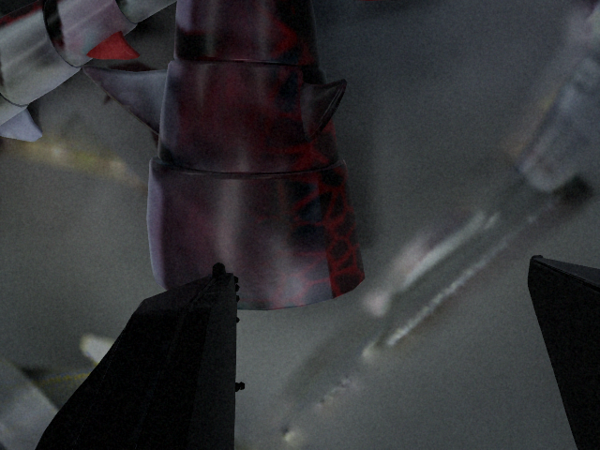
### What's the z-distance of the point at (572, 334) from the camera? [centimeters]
Close to 8.5 cm.

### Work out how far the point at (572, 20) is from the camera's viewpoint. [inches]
The camera is 6.0 in from the point at (572, 20).

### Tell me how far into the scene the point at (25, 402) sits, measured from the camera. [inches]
That's 9.1 in.

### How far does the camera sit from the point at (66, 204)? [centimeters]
It's 20.6 cm away.

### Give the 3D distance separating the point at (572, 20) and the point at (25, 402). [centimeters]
My estimate is 23.7 cm.

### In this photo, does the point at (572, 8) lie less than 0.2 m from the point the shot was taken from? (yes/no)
yes

